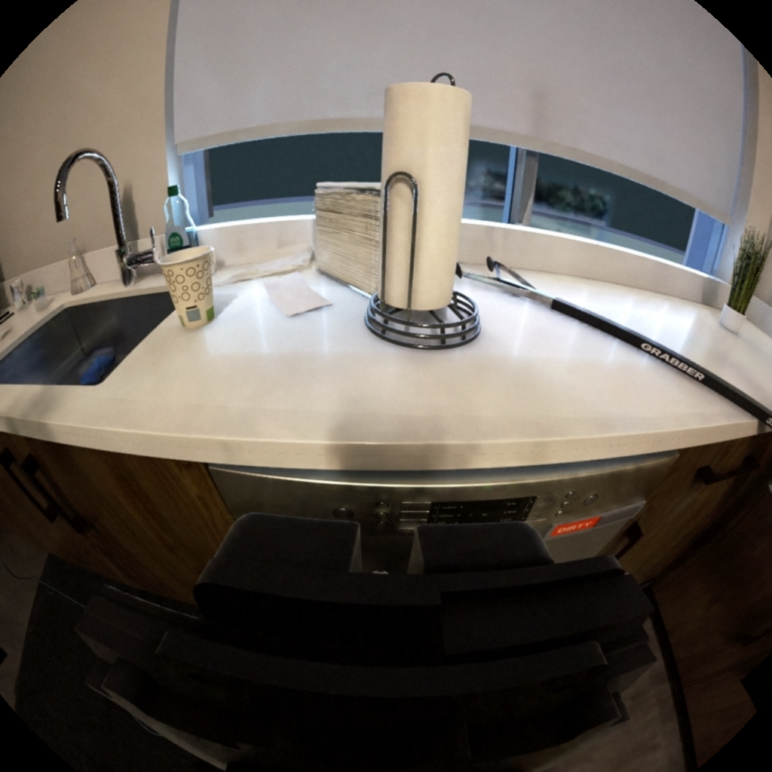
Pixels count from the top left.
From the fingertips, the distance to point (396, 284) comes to 0.34 metres.
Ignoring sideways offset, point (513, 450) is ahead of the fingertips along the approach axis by 0.16 metres.
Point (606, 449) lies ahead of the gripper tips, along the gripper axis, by 0.17 metres.
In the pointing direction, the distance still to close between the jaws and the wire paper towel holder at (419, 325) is 0.31 metres.
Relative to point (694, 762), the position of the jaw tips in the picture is higher.
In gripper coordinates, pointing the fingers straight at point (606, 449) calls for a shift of 0.24 metres right and 0.03 metres down.
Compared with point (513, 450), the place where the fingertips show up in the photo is lower.
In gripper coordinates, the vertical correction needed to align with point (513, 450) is 0.02 metres down.
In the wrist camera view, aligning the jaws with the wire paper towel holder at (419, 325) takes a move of 0.04 metres right and 0.08 metres up.
